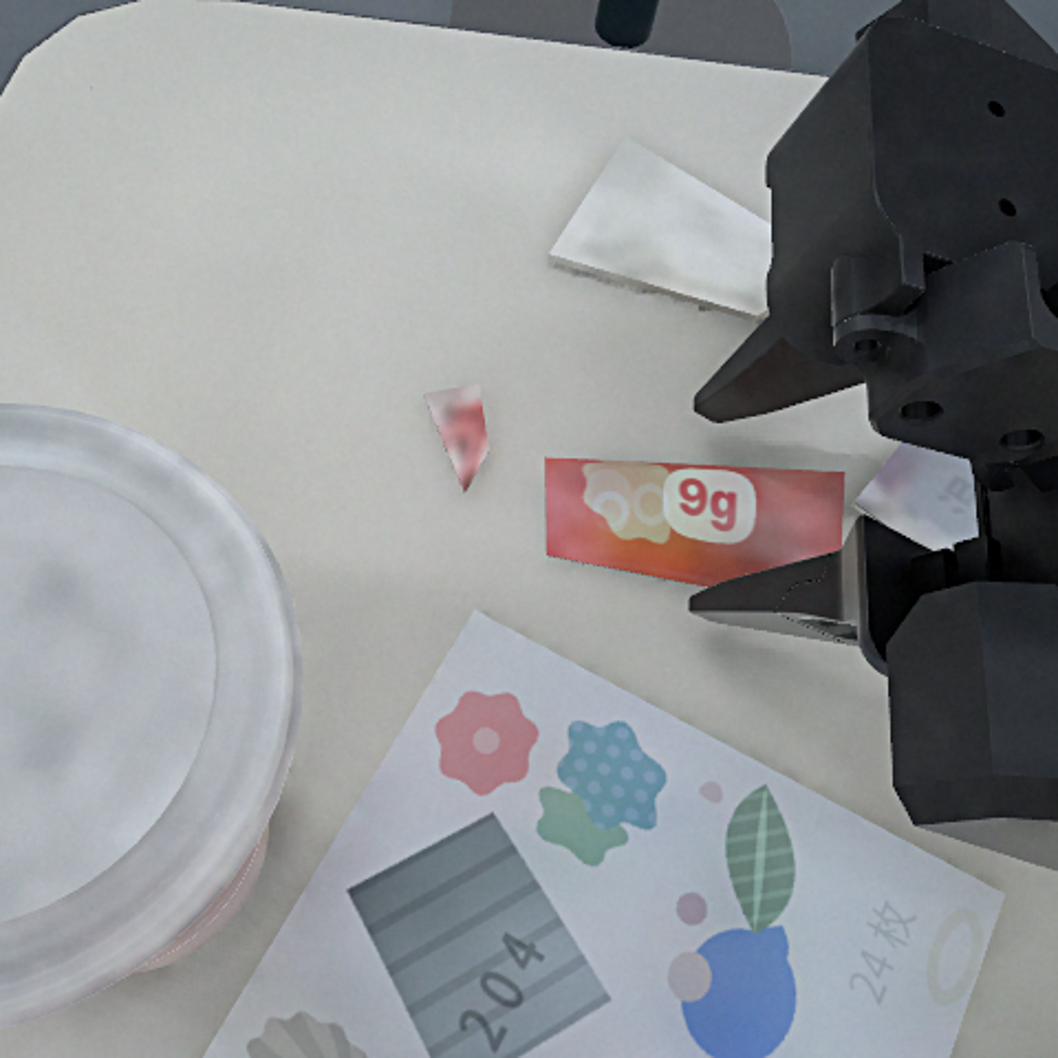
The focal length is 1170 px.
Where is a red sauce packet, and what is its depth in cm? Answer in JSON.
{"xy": [638, 510], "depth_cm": 31.0}
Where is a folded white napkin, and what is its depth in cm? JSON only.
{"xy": [702, 236], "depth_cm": 34.7}
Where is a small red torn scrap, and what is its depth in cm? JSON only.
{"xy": [457, 419], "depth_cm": 32.0}
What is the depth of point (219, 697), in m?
0.163
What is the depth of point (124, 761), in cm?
15.7
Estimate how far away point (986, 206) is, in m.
0.179
